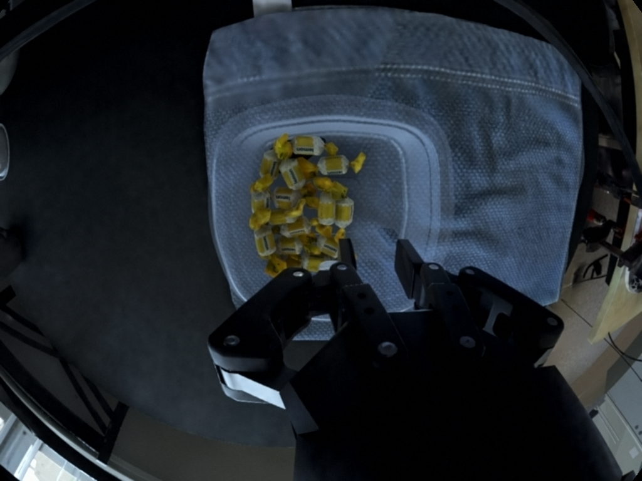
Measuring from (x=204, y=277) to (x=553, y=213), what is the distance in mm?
412

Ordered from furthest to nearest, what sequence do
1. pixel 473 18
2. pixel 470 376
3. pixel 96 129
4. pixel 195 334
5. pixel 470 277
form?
pixel 195 334, pixel 96 129, pixel 473 18, pixel 470 277, pixel 470 376

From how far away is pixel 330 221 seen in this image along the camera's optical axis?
222 mm

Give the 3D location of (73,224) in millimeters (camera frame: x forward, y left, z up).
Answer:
(250, 325, 21)

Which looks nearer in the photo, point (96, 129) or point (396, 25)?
point (396, 25)

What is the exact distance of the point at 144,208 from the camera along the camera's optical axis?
0.245 metres

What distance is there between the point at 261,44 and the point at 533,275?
0.393 meters

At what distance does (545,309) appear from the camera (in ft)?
0.275

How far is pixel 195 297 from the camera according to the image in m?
0.286

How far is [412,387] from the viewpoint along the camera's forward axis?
6.2 cm

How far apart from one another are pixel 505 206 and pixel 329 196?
0.604ft

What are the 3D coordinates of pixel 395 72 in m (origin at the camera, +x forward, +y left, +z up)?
(0.193, -0.063, 0.143)

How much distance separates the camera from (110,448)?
1.130 feet

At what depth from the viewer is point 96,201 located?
0.240 metres

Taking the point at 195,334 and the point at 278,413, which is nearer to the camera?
the point at 195,334

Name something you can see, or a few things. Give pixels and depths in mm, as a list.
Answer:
- chair (74, 422): 337 mm
- sweet (324, 162): 207 mm

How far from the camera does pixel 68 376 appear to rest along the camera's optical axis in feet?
1.337

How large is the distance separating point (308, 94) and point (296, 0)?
9.6cm
